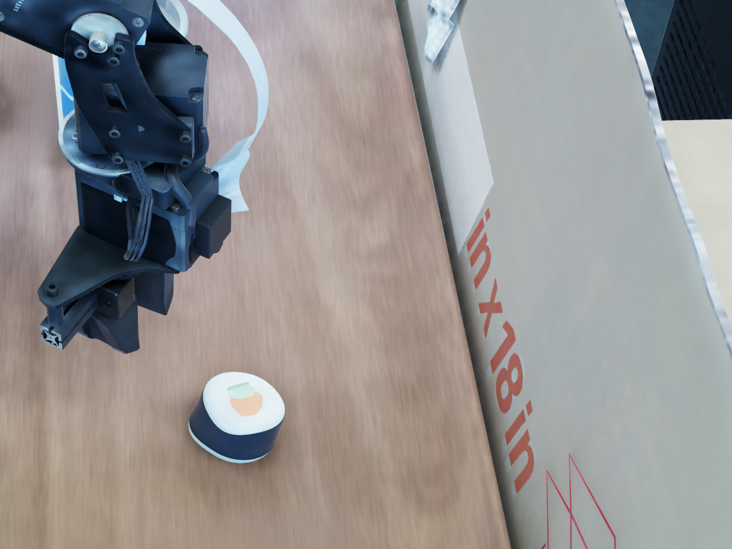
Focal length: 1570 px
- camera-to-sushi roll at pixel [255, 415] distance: 66.7 cm
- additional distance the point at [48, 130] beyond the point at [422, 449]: 10.8 cm
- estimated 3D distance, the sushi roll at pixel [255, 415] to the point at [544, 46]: 22.0 cm
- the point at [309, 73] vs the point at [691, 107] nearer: the point at [309, 73]
